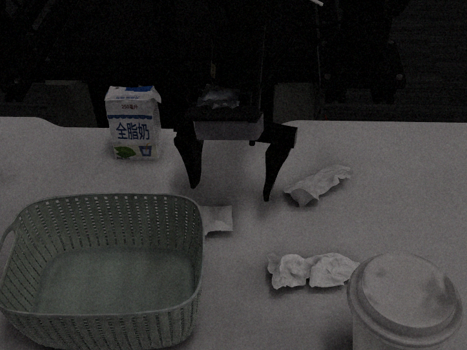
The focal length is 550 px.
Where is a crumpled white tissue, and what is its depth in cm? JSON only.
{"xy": [321, 186], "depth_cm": 70.0}
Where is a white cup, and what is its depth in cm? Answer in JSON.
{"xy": [392, 316], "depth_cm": 43.5}
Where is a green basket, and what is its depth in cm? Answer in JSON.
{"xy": [95, 292], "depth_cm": 63.0}
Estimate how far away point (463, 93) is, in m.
1.984
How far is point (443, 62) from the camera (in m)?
2.131
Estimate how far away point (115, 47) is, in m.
1.029
